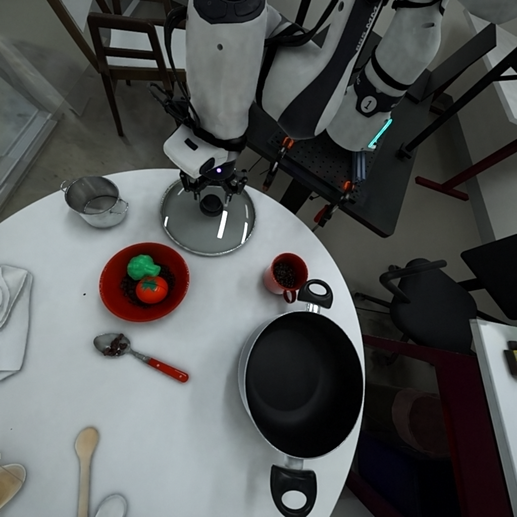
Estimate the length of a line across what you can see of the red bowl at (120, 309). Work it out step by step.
True size ≈ 16.1 cm
Edges: (144, 242), (144, 321)
Size in the image = 321 - 242 = 79 px
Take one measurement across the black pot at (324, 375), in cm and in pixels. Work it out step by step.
True size ≈ 23.7 cm
Edges: (250, 416), (363, 381)
Size in the image = sqrt((363 - 250)^2 + (416 - 381)^2) = 118 px
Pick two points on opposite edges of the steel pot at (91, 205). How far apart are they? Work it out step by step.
True size ≈ 9.6 cm
Edges: (80, 216), (110, 180)
Size in the image = sqrt((110 - 80)^2 + (216 - 180)^2) = 47 px
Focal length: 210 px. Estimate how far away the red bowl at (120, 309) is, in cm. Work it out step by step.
Distance from the camera = focal length * true size / size in the image = 210 * 16.1 / 79 = 42.8 cm
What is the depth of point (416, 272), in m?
0.785
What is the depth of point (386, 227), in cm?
60.1
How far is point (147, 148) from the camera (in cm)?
143.1
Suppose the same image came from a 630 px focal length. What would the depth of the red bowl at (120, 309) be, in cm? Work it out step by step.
Distance from the camera = focal length * true size / size in the image = 630 * 16.1 / 79 = 128.4 cm
